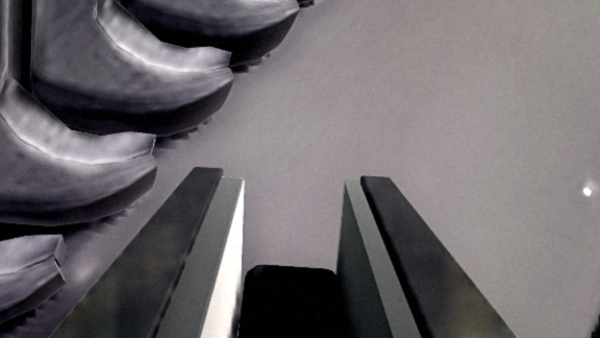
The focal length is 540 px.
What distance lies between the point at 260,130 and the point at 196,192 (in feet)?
0.219

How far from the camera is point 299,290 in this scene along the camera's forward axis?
2.84 inches

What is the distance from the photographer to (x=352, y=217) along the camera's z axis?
6.2 centimetres

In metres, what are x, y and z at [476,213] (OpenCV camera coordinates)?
(0.043, 0.011, 0.133)

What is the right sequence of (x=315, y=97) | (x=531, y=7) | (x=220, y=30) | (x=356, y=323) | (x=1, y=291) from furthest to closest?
(x=531, y=7) > (x=315, y=97) > (x=220, y=30) > (x=1, y=291) > (x=356, y=323)

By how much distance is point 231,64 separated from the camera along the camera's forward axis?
0.422ft

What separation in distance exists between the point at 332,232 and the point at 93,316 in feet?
0.290

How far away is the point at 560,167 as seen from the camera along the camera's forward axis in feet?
0.473

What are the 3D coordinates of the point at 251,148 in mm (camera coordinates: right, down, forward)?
(-11, -5, 127)

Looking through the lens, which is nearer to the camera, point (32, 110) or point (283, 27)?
point (32, 110)

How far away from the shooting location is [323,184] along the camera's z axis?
12.7 centimetres

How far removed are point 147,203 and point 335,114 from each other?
51 mm

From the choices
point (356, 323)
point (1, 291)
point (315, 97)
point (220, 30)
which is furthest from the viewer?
point (315, 97)

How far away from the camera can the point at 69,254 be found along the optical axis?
4.26 inches

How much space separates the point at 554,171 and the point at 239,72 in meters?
0.086

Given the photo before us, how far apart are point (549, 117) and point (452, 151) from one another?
33 millimetres

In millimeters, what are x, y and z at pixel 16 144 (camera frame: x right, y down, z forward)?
(-48, -4, 90)

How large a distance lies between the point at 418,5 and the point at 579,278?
84 millimetres

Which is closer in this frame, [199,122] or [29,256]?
[29,256]

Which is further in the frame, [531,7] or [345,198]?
[531,7]

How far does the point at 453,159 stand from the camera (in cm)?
13.8

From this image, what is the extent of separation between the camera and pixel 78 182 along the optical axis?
9.1 cm

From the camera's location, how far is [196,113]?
11.2 cm
